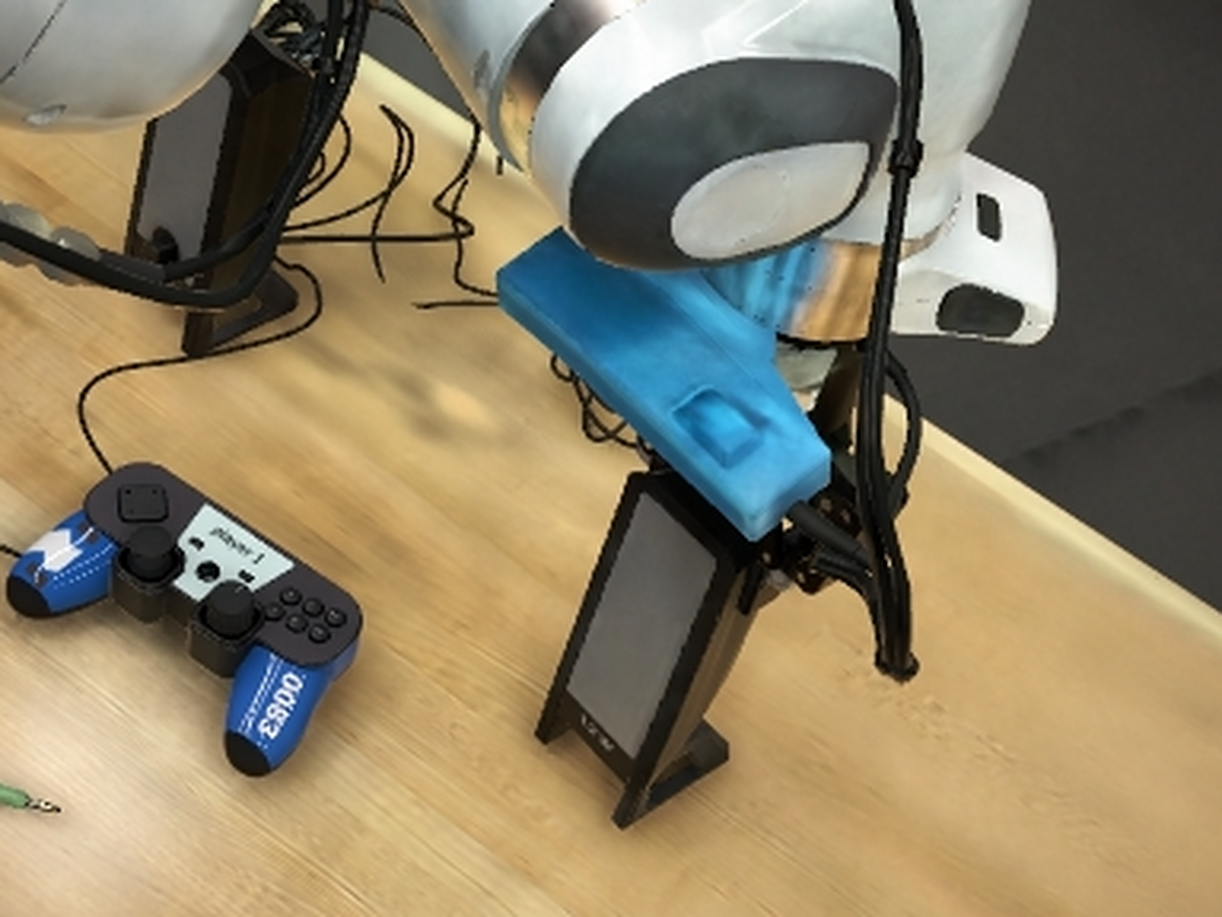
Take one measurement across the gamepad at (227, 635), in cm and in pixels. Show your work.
Real size ≈ 14.4 cm
Edge pixels: (65, 519), (321, 702)
Apparent size = sqrt((321 - 65)^2 + (702 - 519)^2) = 315 px
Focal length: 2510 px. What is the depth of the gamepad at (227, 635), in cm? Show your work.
Distance = focal length * real size / apparent size = 2510 * 14.4 / 315 = 114.7 cm
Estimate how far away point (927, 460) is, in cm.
127.2
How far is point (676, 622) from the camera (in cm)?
102.0
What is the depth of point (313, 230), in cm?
131.1
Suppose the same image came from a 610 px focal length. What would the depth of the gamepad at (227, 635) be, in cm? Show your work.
Distance = focal length * real size / apparent size = 610 * 14.4 / 315 = 27.9 cm
